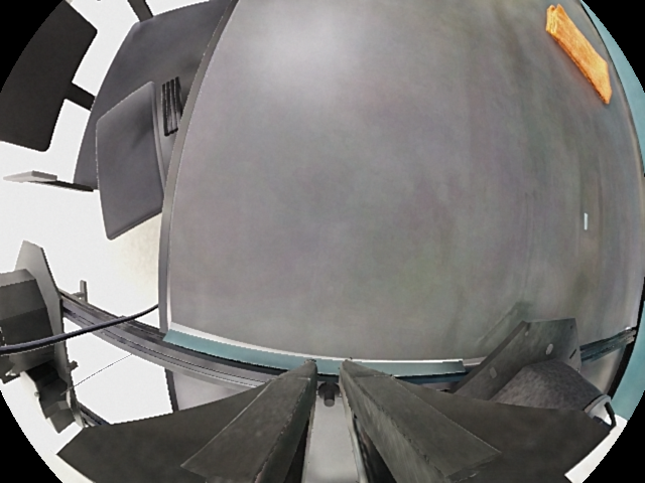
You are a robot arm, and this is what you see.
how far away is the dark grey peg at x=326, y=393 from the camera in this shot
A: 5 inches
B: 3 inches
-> B
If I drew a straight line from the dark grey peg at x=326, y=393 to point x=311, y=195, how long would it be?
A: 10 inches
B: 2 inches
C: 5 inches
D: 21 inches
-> C
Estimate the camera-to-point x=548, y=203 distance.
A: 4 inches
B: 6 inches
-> B
